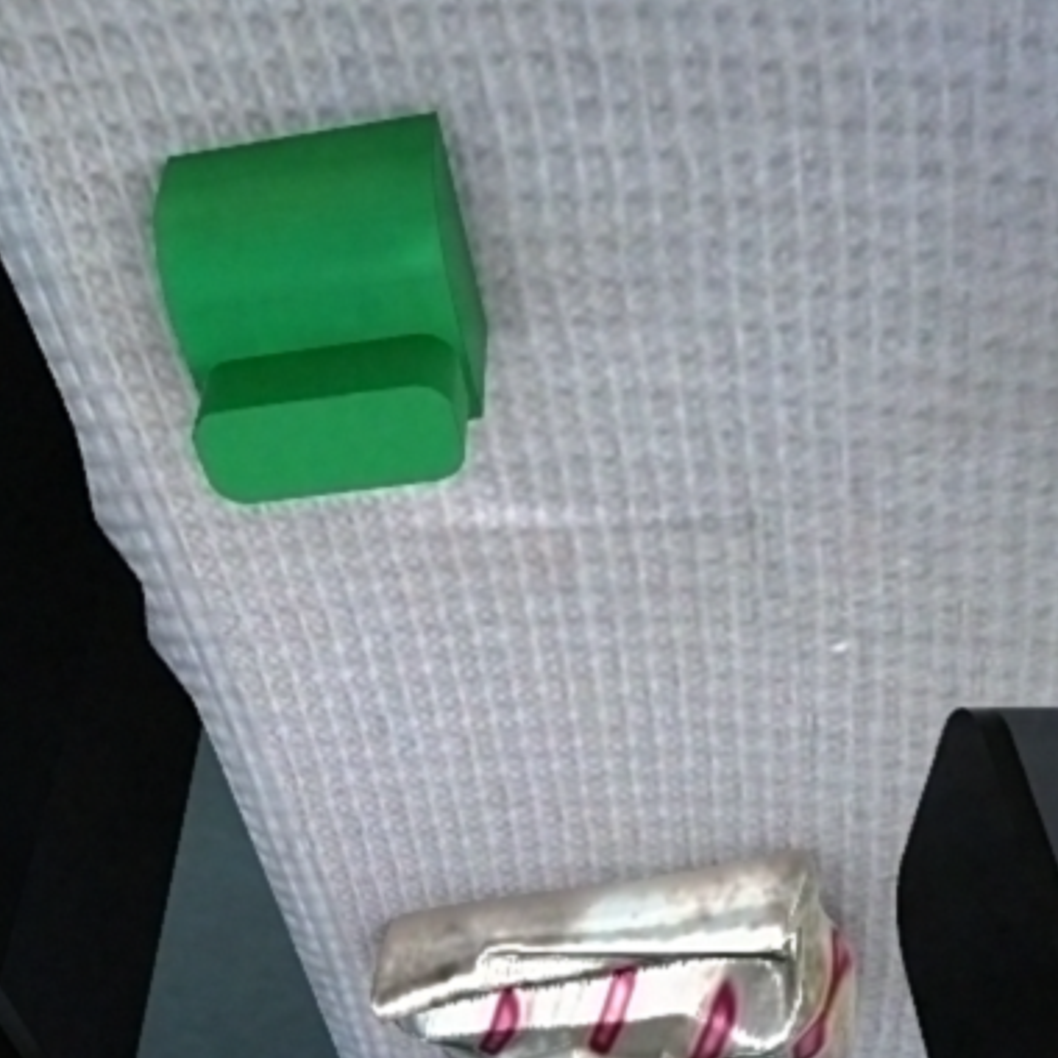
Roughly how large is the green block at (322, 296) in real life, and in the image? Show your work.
Actual span ~ 8.0 cm
Endpoints: (295, 133), (355, 492)
Apparent span = sqrt((355 - 295)**2 + (492 - 133)**2) = 364 px
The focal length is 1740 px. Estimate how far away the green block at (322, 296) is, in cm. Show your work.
Distance = focal length * actual span / apparent span = 1740 * 8.0 / 364 = 38.2 cm
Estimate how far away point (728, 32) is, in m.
0.361
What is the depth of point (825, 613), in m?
0.477
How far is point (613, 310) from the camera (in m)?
0.412
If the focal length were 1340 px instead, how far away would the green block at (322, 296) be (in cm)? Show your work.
Distance = focal length * actual span / apparent span = 1340 * 8.0 / 364 = 29.5 cm
